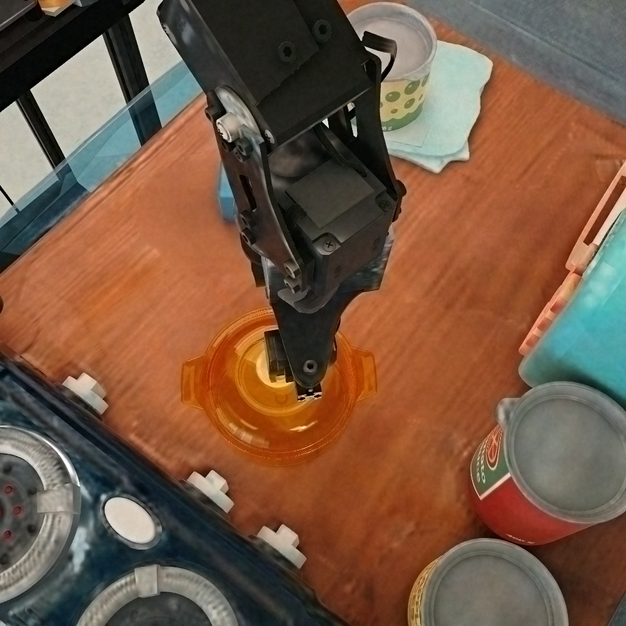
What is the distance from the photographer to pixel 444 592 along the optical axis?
33.4 cm

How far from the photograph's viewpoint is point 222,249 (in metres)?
0.469

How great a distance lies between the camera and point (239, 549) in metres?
0.349

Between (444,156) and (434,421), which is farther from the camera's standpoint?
(444,156)

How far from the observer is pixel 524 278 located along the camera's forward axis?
460 mm

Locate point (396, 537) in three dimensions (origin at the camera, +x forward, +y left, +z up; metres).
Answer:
(0.392, -0.046, -0.125)

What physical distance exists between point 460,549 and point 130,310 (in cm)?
24.7

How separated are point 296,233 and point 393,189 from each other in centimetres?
3.5

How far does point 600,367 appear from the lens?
33.2cm

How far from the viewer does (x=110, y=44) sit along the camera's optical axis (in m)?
0.612

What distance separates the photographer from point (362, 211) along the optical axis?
8.24 inches

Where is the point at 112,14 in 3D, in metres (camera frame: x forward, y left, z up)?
(0.538, 0.153, 0.227)

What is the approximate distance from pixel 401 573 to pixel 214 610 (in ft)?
0.355

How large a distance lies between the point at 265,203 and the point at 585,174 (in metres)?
0.364

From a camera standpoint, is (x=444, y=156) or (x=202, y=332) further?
(x=444, y=156)

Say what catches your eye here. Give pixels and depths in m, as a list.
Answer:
- white stove button (126, 511): 0.354 m
- orange pot (189, 366): 0.393 m
- light blue cloth (447, 119): 0.504 m

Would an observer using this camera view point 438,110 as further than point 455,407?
Yes

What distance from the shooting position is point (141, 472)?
364 mm
